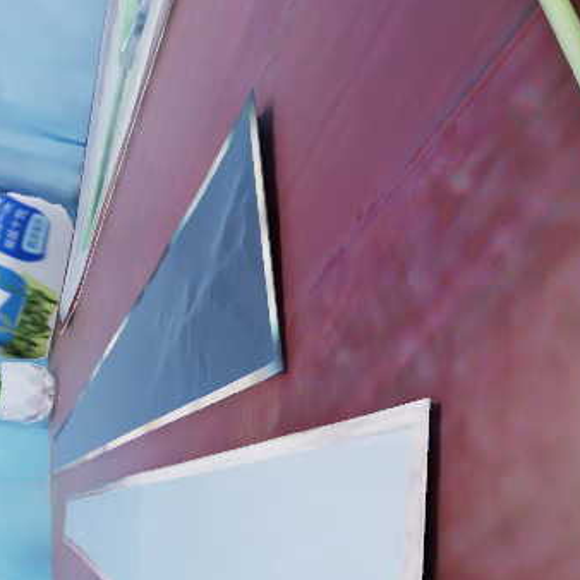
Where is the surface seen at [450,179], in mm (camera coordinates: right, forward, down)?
(41, 154, -26)

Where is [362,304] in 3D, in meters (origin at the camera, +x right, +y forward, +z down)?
(0.022, 0.175, 0.006)

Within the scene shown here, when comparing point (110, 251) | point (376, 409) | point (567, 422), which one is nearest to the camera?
point (567, 422)

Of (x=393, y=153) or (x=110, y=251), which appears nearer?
(x=393, y=153)

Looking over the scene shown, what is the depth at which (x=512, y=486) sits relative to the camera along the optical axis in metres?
0.114

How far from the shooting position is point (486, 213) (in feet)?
0.459

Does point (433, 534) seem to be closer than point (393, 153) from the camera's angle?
Yes

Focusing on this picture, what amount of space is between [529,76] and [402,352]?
6.9 centimetres

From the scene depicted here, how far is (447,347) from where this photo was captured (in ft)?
0.461

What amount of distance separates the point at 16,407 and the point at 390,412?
532 millimetres

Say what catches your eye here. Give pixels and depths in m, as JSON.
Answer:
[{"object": "flat dark blue sheet", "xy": [174, 335], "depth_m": 0.306}, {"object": "small succulent pot", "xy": [7, 385], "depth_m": 0.585}]

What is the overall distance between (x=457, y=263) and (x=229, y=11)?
22.7 cm

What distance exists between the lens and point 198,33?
363mm

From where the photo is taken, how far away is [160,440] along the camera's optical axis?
312 mm

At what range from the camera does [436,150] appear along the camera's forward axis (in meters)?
0.161

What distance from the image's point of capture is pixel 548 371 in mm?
114

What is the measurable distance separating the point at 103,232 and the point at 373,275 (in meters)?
0.375

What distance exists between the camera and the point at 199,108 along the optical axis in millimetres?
340
